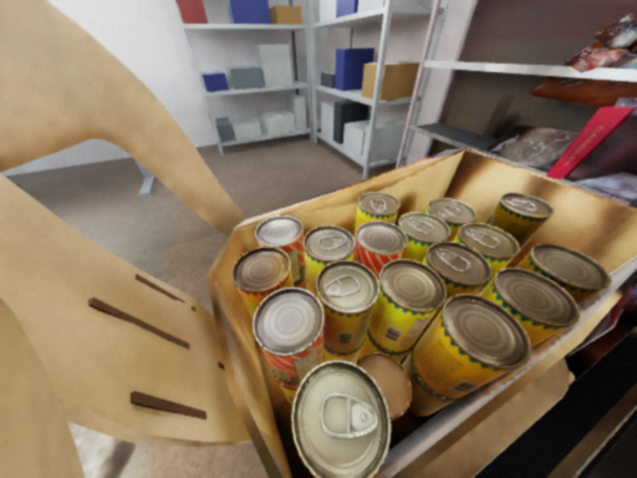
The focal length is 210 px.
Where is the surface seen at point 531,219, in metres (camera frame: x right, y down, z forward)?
(0.251, -0.023, 0.248)

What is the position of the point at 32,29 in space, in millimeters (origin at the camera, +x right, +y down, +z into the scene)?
(-159, -117, 117)

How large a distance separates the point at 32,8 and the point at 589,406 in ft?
3.709

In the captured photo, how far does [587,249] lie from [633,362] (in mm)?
804

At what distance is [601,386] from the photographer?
584mm

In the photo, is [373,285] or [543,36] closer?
[373,285]

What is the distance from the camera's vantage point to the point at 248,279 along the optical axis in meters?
0.188

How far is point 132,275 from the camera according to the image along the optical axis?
0.129m

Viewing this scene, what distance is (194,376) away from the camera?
13.5cm

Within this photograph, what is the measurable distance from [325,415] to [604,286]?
242 millimetres

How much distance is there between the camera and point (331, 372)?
133 millimetres

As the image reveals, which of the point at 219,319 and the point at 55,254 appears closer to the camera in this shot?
the point at 55,254

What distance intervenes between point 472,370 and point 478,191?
0.949 feet

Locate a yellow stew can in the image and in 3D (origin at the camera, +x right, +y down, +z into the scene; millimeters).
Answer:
[409,313], at (71, 58, 164)

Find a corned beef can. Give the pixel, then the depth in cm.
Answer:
(296,328), 15.5 cm

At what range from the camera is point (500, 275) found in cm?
18.6

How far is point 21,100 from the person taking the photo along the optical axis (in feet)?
0.345

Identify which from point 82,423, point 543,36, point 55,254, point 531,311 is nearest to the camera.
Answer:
point 82,423

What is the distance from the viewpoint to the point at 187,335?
15.1cm
